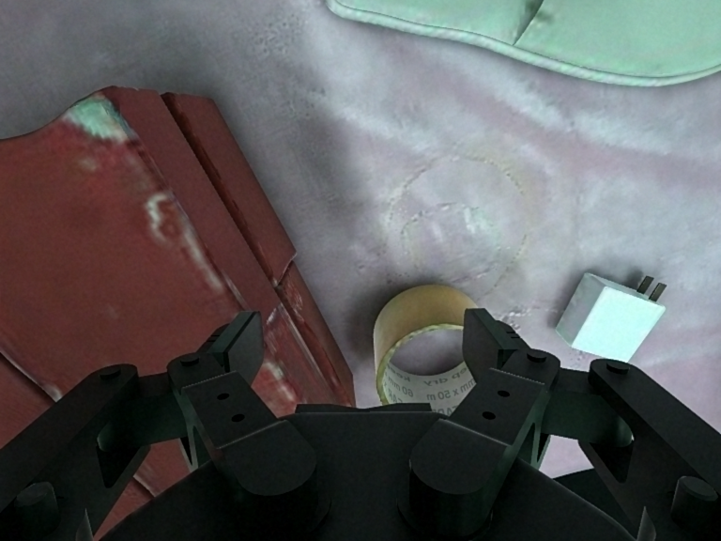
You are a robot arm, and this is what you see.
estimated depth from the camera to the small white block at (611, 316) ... 270 millimeters.
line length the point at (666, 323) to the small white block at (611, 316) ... 72 millimeters.
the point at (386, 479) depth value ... 66 millimeters.
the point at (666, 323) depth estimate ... 303 millimeters.
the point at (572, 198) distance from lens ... 266 millimeters.
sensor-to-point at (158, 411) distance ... 100 millimeters.
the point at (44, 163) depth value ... 146 millimeters.
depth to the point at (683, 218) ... 271 millimeters.
